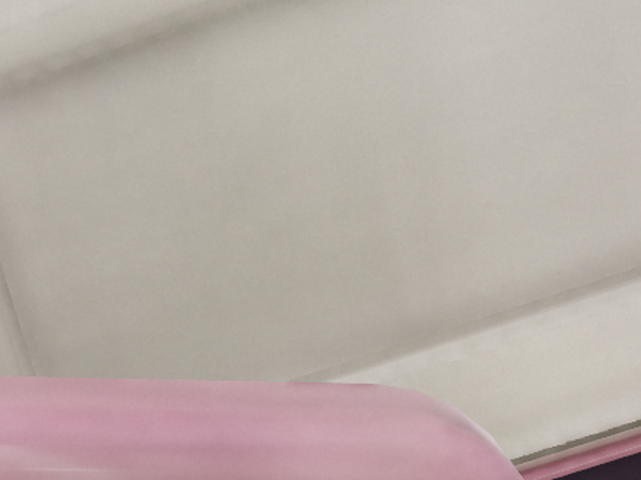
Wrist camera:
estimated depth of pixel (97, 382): 11.3 centimetres
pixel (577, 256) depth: 21.2 centimetres
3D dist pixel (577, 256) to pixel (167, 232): 4.9 centimetres
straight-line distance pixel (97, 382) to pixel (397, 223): 10.4 centimetres
